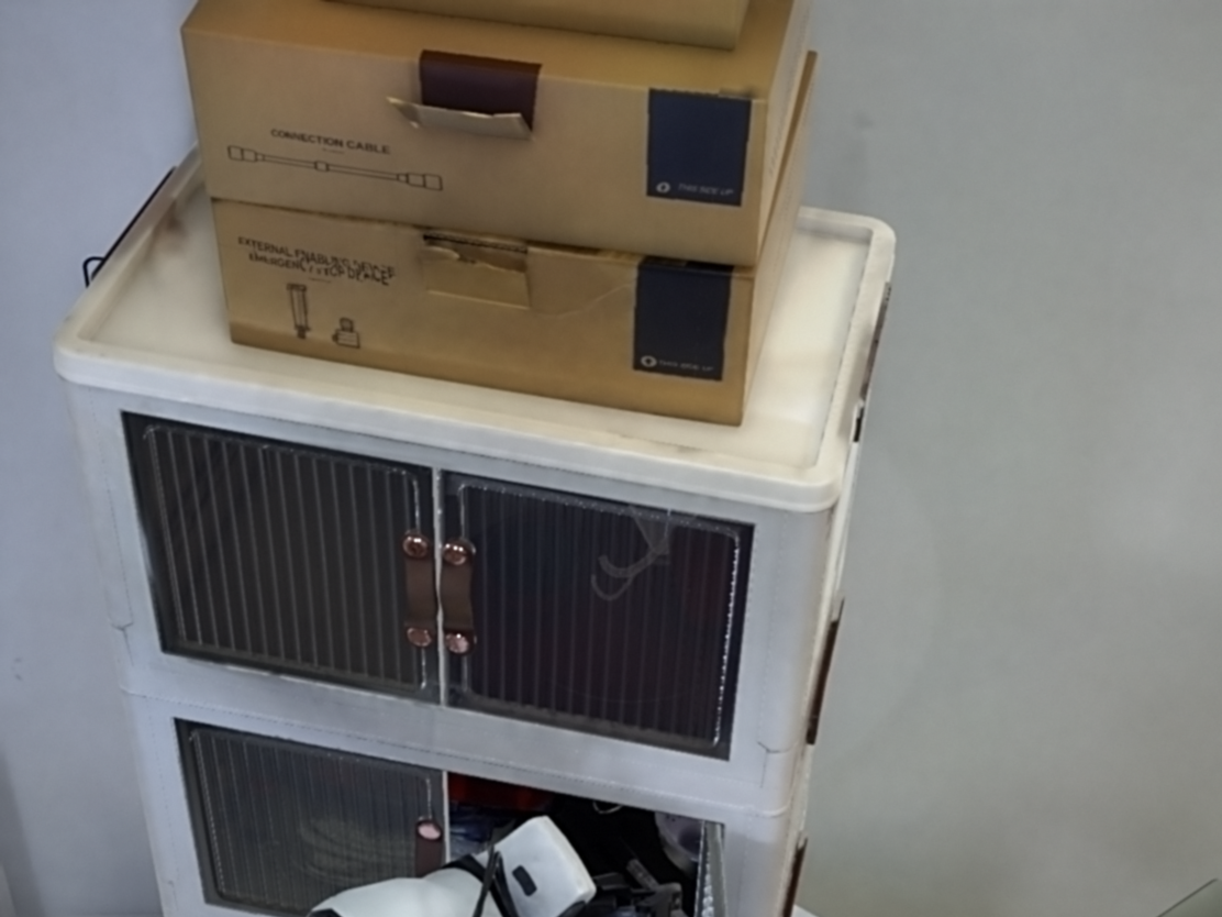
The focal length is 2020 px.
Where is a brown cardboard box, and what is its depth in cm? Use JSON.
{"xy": [367, 128], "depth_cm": 109.2}
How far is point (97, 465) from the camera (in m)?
1.252
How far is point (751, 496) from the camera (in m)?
1.165
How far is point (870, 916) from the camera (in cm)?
213.6
